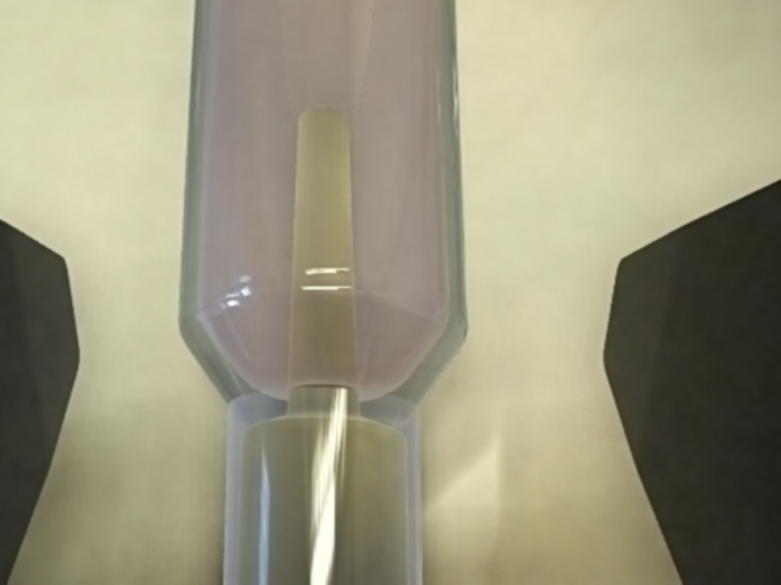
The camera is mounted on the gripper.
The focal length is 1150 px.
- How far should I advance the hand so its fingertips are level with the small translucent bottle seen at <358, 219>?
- 1.5 centimetres
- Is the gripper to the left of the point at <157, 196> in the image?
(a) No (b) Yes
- a
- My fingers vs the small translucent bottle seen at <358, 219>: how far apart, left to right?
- 0.2 centimetres right
